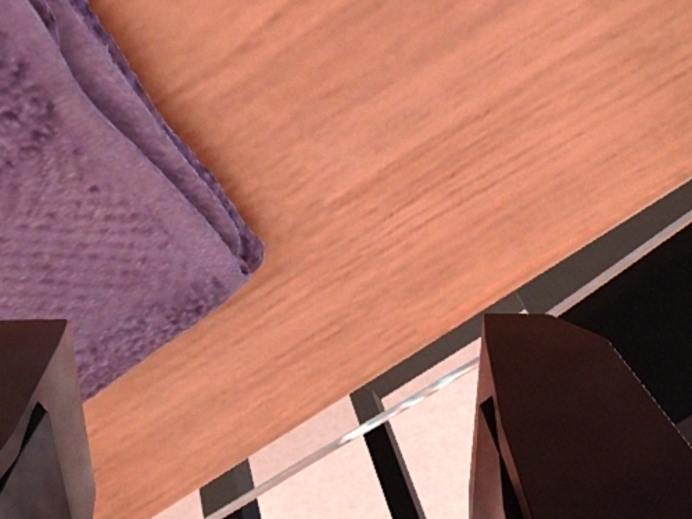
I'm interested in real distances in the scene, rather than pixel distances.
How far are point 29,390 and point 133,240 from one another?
127 millimetres

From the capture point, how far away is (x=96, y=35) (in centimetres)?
19.0

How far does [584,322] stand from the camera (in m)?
0.575

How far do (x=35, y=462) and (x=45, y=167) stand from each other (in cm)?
12.1

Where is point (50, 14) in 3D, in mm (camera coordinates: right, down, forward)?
(-52, -43, 180)

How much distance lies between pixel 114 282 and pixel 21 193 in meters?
0.028

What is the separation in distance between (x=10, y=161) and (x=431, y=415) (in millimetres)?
1212

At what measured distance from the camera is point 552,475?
0.233ft

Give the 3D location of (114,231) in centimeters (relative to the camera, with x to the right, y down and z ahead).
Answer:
(-4.7, -0.6, 20.5)

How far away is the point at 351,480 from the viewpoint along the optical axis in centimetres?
140.5

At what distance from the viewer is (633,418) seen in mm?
77

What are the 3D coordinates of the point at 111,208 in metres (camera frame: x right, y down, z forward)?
(-0.047, -0.010, 0.202)

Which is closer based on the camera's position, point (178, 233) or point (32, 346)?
point (32, 346)

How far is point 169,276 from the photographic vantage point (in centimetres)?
21.4

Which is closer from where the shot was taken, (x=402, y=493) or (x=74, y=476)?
(x=74, y=476)

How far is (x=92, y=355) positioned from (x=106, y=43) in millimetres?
70

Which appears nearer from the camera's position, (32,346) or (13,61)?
(32,346)

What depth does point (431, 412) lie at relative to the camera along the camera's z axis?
4.472 feet

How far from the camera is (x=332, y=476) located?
1.390m

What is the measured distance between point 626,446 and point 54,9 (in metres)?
0.143

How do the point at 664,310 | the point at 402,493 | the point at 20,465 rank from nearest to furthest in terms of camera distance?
1. the point at 20,465
2. the point at 664,310
3. the point at 402,493

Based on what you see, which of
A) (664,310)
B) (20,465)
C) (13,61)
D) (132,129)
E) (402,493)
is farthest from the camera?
(402,493)

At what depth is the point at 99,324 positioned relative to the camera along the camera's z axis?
0.219m
